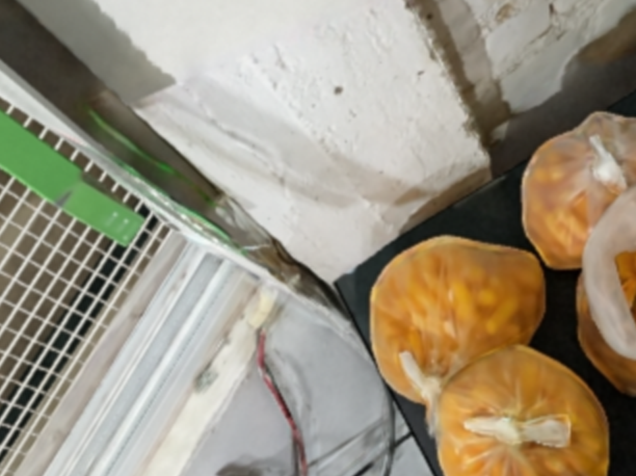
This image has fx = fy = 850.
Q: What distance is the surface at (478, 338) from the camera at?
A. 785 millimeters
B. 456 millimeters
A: A. 785 millimeters
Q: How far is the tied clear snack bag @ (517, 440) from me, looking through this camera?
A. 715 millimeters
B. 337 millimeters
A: A. 715 millimeters
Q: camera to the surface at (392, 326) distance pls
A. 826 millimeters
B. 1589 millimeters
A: A. 826 millimeters
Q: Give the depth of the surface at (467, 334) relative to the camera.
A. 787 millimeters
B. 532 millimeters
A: A. 787 millimeters
